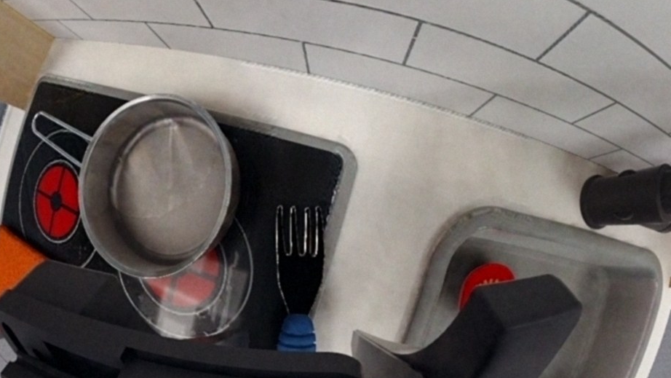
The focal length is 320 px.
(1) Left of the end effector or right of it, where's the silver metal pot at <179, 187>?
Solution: left
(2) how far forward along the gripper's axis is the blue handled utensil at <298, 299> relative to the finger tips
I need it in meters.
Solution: around 0.02 m
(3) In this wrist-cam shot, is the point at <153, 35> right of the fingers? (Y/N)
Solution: N
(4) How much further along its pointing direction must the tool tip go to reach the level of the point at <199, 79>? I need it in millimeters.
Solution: around 91 mm
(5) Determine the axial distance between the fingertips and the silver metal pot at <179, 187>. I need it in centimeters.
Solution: around 5 cm
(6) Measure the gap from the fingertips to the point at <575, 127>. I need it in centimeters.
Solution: around 18 cm
